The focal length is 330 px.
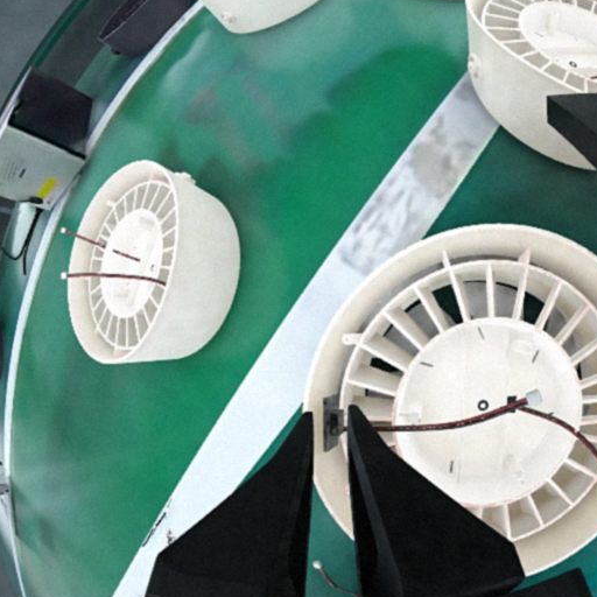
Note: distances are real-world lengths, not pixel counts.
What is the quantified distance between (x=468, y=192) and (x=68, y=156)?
46.1cm

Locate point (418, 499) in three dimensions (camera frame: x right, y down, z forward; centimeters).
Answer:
(2.1, 3.6, 4.8)

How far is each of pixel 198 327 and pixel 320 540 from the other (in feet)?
0.534

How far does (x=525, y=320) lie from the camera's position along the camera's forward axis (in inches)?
5.52

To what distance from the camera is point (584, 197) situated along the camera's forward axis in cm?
12.8

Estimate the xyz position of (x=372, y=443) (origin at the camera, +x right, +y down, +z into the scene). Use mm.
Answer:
(18, 36, 73)

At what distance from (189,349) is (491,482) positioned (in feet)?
0.664

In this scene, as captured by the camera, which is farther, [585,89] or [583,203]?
[583,203]

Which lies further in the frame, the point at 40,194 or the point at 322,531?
the point at 40,194

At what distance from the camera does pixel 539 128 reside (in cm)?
12.3

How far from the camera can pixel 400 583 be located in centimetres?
3.0

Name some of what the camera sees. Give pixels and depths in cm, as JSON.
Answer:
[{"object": "white housing", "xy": [149, 231], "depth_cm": 23.5}, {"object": "small wired component", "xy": [529, 398], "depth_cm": 7.0}]

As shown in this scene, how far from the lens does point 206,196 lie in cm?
21.7

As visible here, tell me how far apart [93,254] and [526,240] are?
0.295m

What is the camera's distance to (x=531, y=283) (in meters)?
0.121

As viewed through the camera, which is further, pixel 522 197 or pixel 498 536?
pixel 522 197

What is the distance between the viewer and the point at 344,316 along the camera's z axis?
0.118 metres

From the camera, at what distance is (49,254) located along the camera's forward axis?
0.394 m
